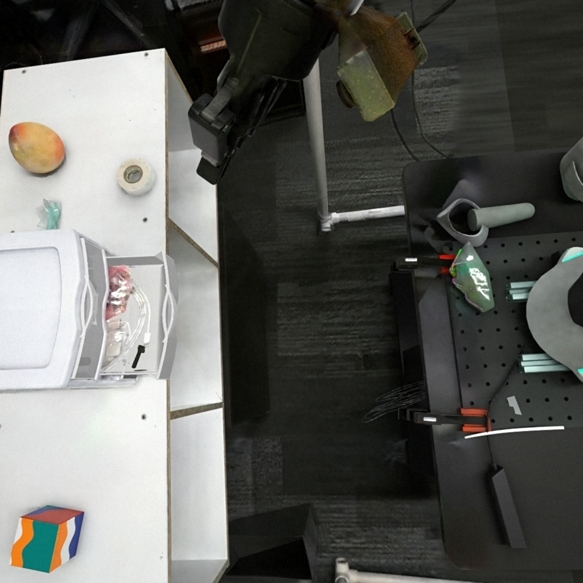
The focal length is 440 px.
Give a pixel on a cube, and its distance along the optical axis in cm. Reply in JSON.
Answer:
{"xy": [40, 527], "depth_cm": 55.2}

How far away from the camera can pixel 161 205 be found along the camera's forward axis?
68.5cm

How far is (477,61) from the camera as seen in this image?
1595 millimetres

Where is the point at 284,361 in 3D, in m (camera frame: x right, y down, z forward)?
(-0.022, 0.235, 1.456)

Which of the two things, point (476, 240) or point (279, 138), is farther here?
point (279, 138)

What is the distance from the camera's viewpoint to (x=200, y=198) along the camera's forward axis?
39.72 inches

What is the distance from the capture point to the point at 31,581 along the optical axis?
0.595m

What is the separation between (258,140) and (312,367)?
86.0 cm

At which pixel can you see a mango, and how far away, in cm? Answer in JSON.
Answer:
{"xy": [41, 150], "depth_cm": 66.4}

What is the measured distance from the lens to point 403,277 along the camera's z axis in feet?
4.470

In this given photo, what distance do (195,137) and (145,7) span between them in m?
1.890

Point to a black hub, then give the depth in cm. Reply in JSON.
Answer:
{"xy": [504, 510], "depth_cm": 57.2}

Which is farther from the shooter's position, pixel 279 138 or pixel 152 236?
pixel 279 138

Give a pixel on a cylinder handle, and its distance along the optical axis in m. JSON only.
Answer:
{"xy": [483, 224], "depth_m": 0.652}

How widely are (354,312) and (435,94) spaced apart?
2.810 ft

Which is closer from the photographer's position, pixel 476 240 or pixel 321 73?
pixel 476 240

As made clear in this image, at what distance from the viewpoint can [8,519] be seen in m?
0.615

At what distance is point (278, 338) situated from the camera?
1.474 m

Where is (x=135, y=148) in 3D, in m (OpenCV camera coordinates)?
(-0.254, -0.232, 0.710)

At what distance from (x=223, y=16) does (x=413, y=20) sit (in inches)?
17.35

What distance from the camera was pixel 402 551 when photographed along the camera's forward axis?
4.282 feet
